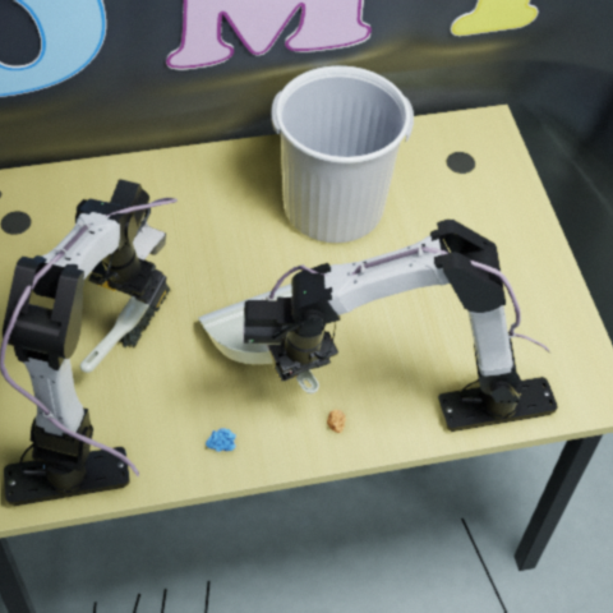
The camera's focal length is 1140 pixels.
Operator: From the camera, how far is the small white broom at pixel (133, 322)?
Robot: roughly 6.6 feet
Operator: Let me know the depth of the blue crumpled paper at pixel (219, 442).
Robot: roughly 6.2 feet
Operator: What is the longest measurement of the ribbed garbage bin at pixel (370, 115)?
Robot: roughly 1.1 feet
Operator: So how far away from us is the ribbed garbage bin at pixel (370, 115) in this picture?
Robot: roughly 7.1 feet
Operator: Does the ribbed garbage bin at pixel (370, 115) measure less than 0.88 feet from side to side?
Robot: yes
